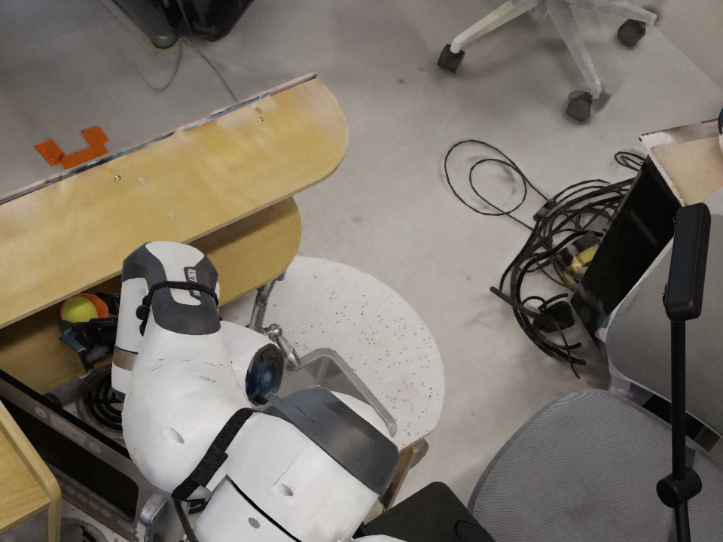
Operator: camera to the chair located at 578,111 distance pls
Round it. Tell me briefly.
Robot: About 3.3 metres from the camera.
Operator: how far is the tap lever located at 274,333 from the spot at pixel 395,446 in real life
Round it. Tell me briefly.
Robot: 1.0 metres
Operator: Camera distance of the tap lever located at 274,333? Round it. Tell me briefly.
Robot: Close to 2.0 metres.
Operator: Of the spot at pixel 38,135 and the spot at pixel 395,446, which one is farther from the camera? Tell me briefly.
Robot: The spot at pixel 38,135 is further.
